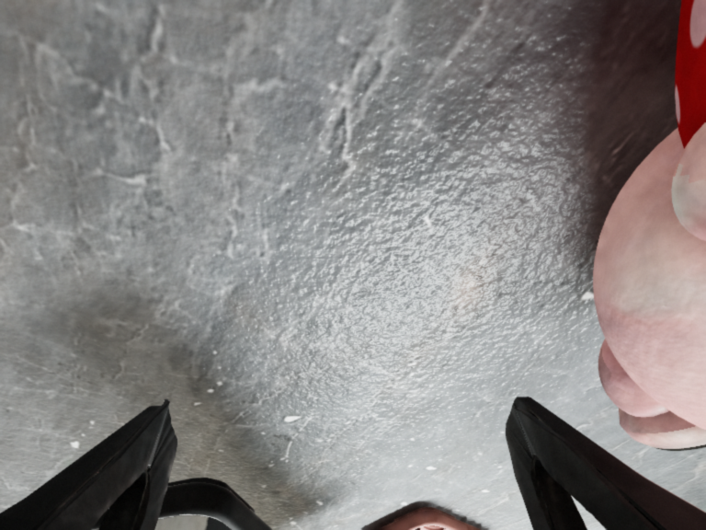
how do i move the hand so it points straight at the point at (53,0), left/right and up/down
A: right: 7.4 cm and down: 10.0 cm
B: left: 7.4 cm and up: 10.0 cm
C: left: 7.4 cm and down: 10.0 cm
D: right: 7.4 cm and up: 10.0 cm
B
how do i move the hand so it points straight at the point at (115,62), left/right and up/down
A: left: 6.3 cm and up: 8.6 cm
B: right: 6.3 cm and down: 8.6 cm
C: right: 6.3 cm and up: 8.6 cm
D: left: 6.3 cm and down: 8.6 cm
A
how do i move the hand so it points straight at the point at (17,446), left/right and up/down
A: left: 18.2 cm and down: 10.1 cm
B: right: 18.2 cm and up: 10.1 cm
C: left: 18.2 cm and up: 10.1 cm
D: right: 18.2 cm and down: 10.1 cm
A
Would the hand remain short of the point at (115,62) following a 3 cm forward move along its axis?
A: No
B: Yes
B
